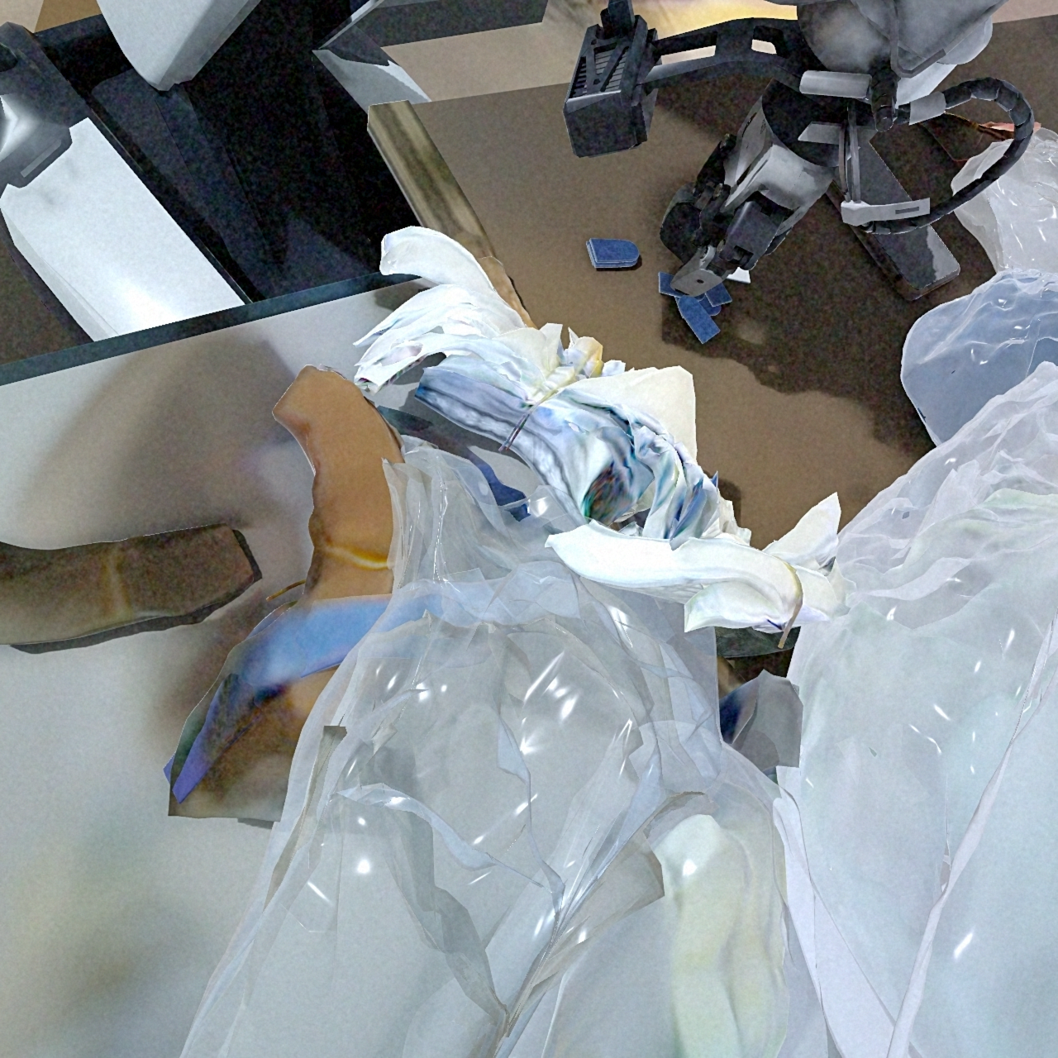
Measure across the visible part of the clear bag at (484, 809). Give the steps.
True size ≈ 14.4 cm
Edge pixels: (296, 747), (662, 869)
Size in pixels = √((662 − 296)² + (869 − 747)²) = 386 px
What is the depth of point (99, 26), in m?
0.878
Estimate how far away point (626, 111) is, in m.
0.294
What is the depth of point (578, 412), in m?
0.323
